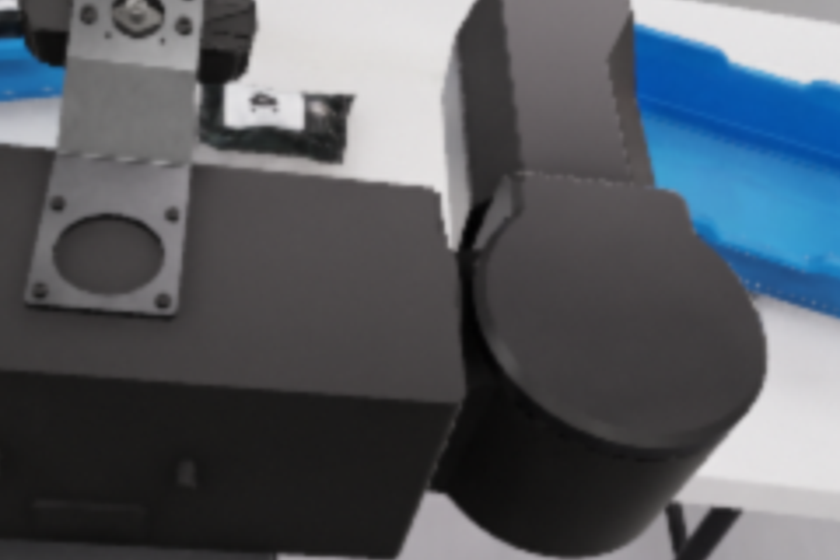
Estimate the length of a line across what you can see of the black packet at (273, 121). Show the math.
Physical size ≈ 12.0 cm
Opposite edges: (199, 113), (346, 129)
Size in pixels = √((346 − 199)² + (129 − 113)²) = 148 px
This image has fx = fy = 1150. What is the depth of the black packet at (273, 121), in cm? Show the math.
Distance from the camera = focal length × physical size ÷ size in pixels = 1150 × 12.0 ÷ 148 = 93.2 cm
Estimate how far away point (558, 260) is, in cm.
45.9
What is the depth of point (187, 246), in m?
0.43
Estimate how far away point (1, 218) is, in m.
0.42
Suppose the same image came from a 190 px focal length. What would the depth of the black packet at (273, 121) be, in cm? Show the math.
Distance from the camera = focal length × physical size ÷ size in pixels = 190 × 12.0 ÷ 148 = 15.4 cm
